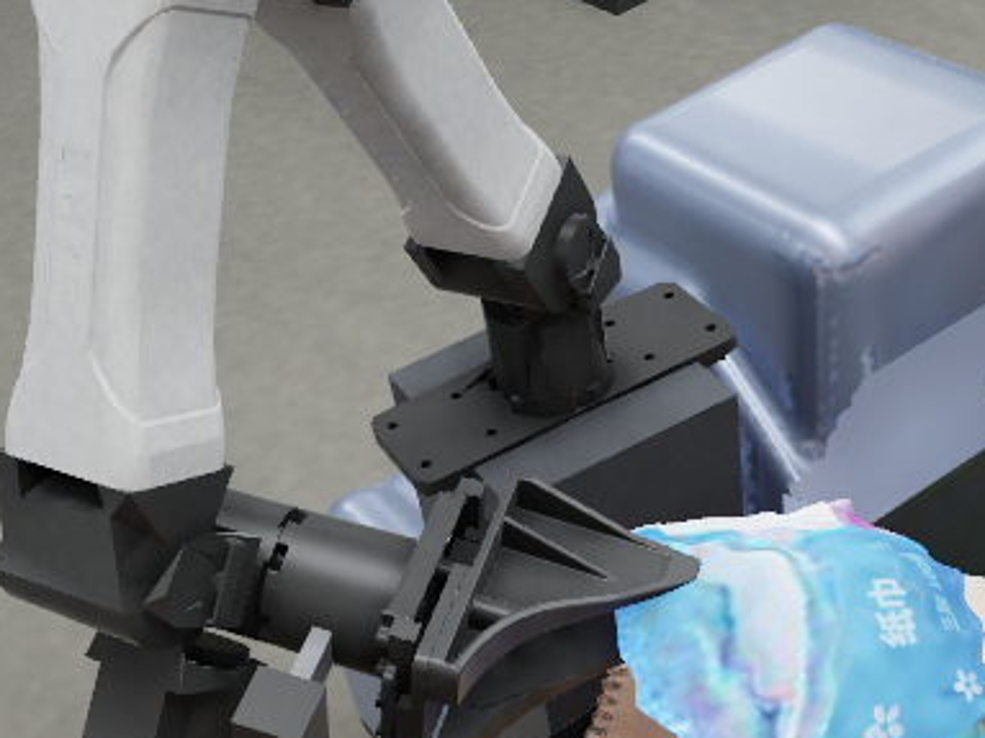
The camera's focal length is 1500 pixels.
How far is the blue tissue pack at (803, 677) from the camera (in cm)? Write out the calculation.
True span ≈ 12.9 cm
Endpoints: (635, 700), (982, 654)
Span in pixels = sqrt((982 - 635)^2 + (700 - 654)^2) = 350 px
Distance from the camera = focal length * true span / span in pixels = 1500 * 12.9 / 350 = 55.3 cm
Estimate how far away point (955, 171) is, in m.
0.853
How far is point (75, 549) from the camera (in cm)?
52.6
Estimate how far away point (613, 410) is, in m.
0.803
